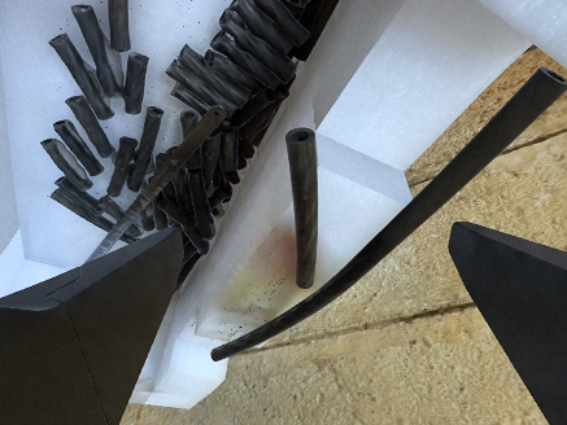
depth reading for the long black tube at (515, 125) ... 12.3 centimeters
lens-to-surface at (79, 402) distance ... 6.4 centimeters
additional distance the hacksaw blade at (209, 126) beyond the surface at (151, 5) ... 4.2 centimeters
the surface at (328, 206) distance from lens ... 17.1 centimeters
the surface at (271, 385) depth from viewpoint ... 45.1 centimeters
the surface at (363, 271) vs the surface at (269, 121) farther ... the surface at (269, 121)
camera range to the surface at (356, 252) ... 19.7 centimeters
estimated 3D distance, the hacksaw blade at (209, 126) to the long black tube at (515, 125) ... 18.5 centimeters
